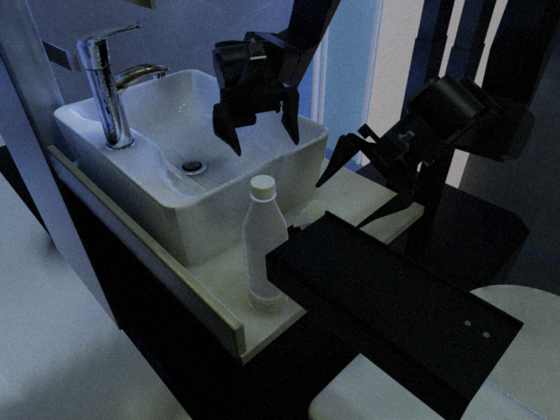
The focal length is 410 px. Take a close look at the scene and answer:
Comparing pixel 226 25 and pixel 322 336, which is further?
pixel 226 25

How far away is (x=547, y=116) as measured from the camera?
53.53 inches

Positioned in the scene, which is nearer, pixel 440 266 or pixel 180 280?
pixel 180 280

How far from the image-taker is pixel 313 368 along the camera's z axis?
2.689 feet

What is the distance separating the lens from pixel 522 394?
720mm

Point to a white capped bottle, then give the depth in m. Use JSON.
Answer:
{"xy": [266, 188], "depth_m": 0.477}

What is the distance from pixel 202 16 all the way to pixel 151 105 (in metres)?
0.773

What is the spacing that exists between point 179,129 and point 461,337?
867 millimetres

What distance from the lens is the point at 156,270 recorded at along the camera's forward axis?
2.152 ft

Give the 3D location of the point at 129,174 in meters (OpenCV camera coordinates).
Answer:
(-0.246, -0.058, 0.663)

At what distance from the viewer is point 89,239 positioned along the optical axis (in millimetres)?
1009

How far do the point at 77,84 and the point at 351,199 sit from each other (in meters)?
1.073

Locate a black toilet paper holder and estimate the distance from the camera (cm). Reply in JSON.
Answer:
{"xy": [321, 261], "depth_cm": 34.5}

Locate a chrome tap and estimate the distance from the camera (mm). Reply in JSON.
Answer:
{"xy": [116, 136], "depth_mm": 707}

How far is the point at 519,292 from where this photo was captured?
0.908 m

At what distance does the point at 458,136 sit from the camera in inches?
18.46

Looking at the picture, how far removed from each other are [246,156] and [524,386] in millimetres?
701

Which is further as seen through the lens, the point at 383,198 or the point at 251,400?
the point at 383,198

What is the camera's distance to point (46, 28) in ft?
4.068

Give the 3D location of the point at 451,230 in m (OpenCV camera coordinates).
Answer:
(0.549, 0.065, 1.296)
